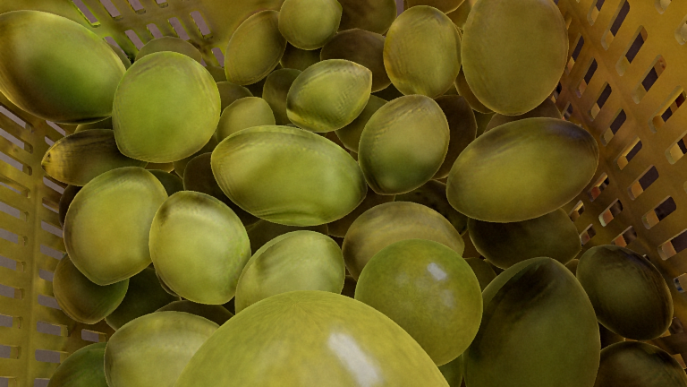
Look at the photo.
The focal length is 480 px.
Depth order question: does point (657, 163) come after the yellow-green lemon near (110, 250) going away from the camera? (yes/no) No
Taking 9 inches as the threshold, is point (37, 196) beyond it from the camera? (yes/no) Yes
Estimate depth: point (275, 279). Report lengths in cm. ~22.1 centimetres
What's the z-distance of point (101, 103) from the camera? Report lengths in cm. ~28.2 centimetres
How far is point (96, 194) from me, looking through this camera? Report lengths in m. ~0.251 metres
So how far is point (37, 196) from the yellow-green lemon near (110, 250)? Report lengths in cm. ~8.6 centimetres
